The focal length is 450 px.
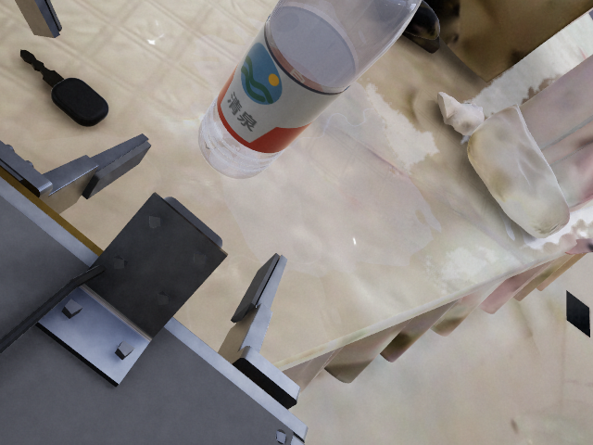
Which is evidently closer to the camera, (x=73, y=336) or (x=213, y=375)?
(x=73, y=336)

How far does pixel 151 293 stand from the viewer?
0.130m

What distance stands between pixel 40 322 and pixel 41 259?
0.021 metres

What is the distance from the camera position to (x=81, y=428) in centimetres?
10.8

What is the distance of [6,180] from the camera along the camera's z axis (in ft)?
0.460

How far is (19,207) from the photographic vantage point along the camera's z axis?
0.435ft

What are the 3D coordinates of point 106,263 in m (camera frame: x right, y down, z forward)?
(-0.054, 0.012, 0.127)

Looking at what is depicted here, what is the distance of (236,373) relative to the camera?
0.148 m

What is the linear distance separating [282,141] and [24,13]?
15.9 cm

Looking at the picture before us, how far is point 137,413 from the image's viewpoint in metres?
0.119

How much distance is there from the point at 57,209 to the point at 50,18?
11.6 centimetres

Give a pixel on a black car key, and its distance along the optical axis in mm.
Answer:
(65, 95), 297 mm

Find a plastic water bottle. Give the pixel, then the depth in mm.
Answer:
[343, 33], 219 mm

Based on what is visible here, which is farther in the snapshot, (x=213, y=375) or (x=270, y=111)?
(x=270, y=111)

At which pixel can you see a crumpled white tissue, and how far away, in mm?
(466,115), 517 mm

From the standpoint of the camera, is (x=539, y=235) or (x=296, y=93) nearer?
(x=296, y=93)

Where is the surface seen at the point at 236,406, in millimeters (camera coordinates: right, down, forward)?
(-19, 57, 141)

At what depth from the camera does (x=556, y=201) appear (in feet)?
1.593

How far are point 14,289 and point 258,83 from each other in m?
0.185

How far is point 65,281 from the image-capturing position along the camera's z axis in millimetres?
128
